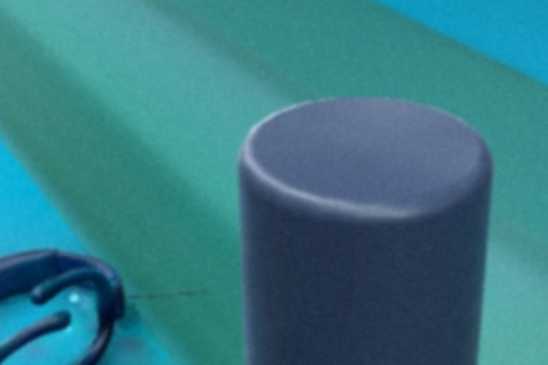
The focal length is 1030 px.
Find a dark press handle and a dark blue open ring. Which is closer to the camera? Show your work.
Dark press handle: at (384, 214), depth ≈ 7.8 cm
Dark blue open ring: at (109, 289), depth ≈ 74.9 cm
Compare the depths: 7.8 < 74.9
Answer: dark press handle
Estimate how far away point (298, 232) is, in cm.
8.0
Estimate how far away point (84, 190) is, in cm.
97.7
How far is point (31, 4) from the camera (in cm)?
142.0
